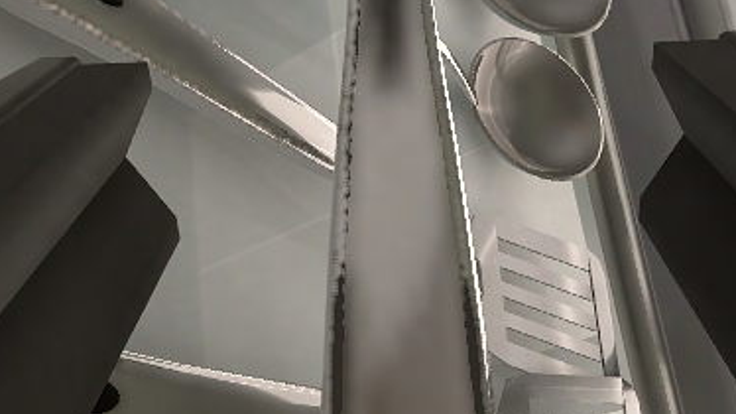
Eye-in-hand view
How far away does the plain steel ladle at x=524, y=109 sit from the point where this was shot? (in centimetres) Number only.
44.4

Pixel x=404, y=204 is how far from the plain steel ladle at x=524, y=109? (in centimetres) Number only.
34.4

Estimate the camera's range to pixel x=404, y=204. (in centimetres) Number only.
11.1

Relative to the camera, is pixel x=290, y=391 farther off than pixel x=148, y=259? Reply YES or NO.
YES

